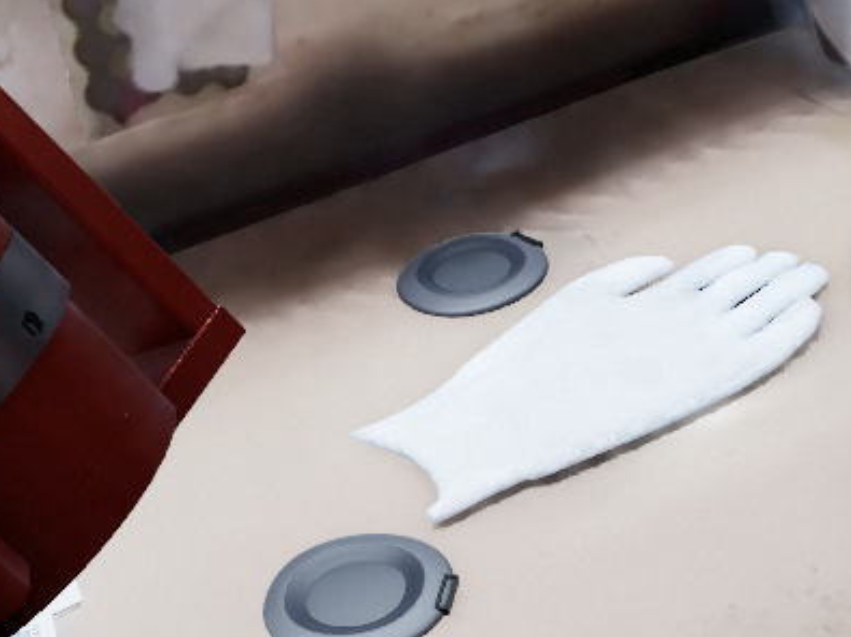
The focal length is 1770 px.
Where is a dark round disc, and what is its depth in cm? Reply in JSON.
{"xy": [319, 601], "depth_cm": 60.5}
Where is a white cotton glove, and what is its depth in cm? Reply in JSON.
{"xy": [490, 416], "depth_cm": 67.4}
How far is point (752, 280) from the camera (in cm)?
73.9
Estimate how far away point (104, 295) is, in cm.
31.2
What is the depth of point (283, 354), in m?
0.737
